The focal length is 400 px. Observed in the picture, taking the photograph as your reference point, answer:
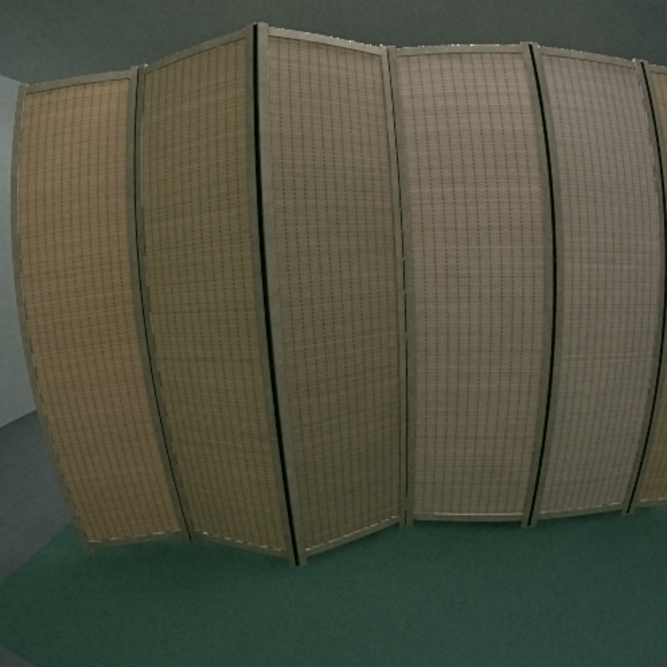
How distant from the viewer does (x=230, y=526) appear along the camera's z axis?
1.268m

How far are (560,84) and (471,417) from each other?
1.175 m

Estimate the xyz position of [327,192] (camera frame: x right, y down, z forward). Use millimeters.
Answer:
(-18, -400, 1088)

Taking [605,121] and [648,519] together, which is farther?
[648,519]

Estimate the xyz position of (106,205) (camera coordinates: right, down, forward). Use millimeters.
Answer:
(-722, -410, 1084)

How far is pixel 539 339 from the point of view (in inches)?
45.79

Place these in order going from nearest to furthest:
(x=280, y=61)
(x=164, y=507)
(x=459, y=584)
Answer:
(x=280, y=61)
(x=459, y=584)
(x=164, y=507)

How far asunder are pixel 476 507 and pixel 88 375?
4.761ft

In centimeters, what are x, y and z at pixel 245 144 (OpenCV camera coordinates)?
(-24.1, -51.6, 98.7)

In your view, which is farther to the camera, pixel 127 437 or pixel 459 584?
pixel 127 437

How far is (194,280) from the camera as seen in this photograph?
110.8cm

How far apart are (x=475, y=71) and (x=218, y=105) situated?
2.672ft

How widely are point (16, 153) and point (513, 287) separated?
1.676m

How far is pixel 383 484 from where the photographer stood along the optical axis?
133.3 cm

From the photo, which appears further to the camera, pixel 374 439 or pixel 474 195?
pixel 374 439

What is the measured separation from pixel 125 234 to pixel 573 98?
152.0 cm

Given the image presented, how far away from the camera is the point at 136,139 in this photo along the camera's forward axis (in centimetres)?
107.1

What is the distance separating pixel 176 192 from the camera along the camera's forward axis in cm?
107.2

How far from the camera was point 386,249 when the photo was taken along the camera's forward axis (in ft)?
3.944

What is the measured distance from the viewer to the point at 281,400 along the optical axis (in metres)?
1.107

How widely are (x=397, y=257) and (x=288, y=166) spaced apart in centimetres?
43.6

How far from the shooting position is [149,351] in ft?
3.934

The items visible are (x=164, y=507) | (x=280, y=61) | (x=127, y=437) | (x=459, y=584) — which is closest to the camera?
(x=280, y=61)
